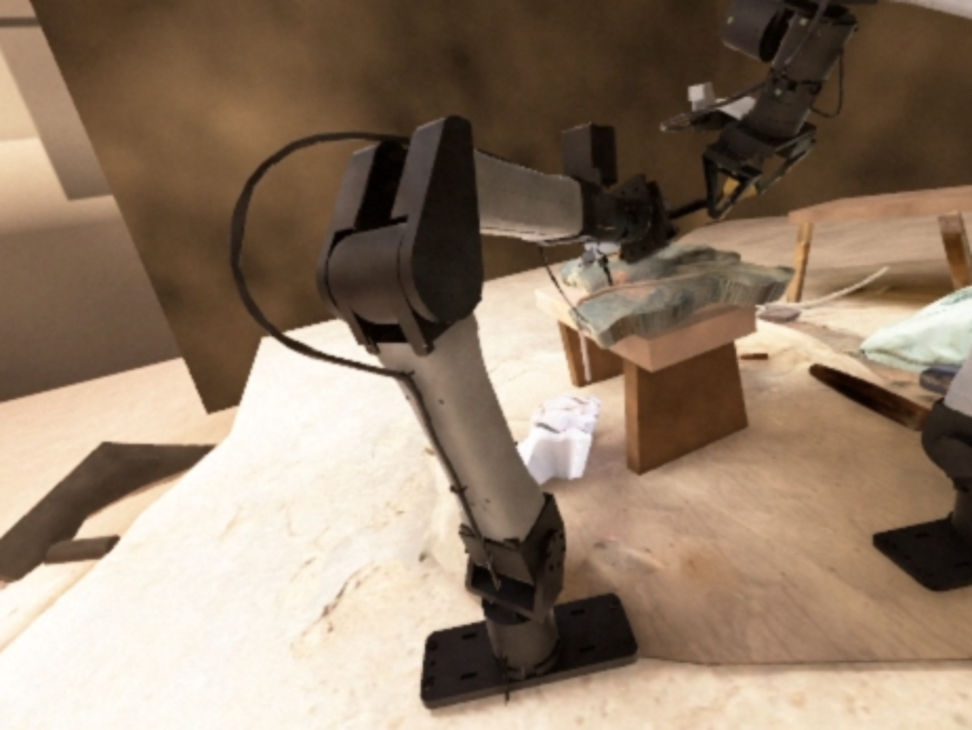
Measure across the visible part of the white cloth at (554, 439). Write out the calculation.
Physical span: about 14.6 cm
Edge pixels: (543, 481), (567, 395)
Span in the image = sqrt((567 - 543)^2 + (481 - 395)^2) = 89 px
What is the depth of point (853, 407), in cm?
71.2
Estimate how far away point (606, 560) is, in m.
0.50
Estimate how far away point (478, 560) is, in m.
0.40
